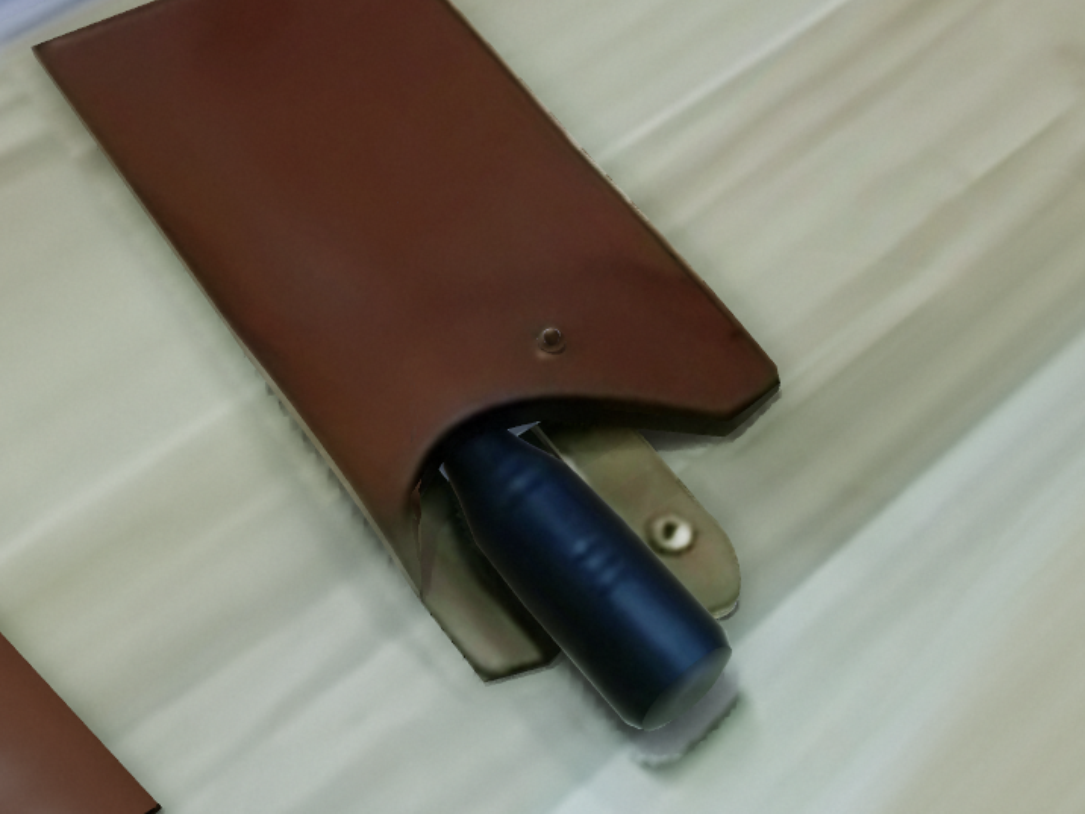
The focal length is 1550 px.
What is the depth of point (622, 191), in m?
0.46
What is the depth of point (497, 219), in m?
0.44
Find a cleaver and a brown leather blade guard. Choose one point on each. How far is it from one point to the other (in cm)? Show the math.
Cleaver: pixel (529, 543), depth ~ 36.8 cm
Brown leather blade guard: pixel (364, 338), depth ~ 40.2 cm
Difference in the image plane ~ 6.9 cm
Depth difference = 40.2 - 36.8 = 3.4 cm
Total distance = sqrt(difference in the image plane**2 + depth difference**2) = sqrt(6.9**2 + 3.4**2) = 7.7 cm
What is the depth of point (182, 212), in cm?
43.7
